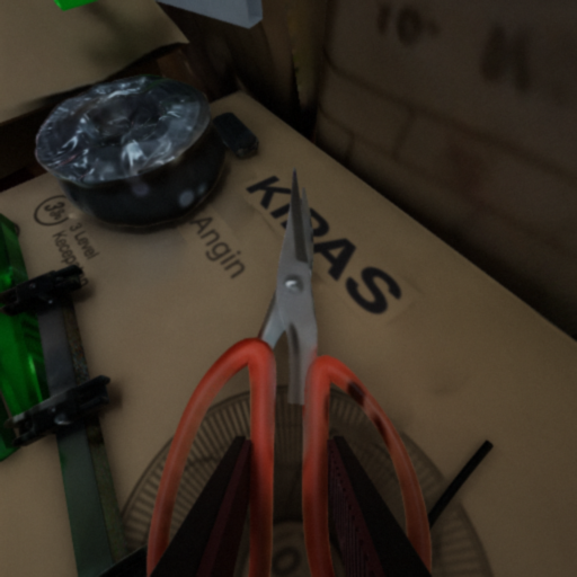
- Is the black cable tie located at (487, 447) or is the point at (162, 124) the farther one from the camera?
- The point at (162, 124) is the more distant one.
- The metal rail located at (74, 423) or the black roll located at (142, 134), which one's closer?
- The metal rail is nearer.
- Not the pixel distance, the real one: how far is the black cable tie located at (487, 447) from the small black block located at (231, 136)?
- Estimated: 0.320 m.
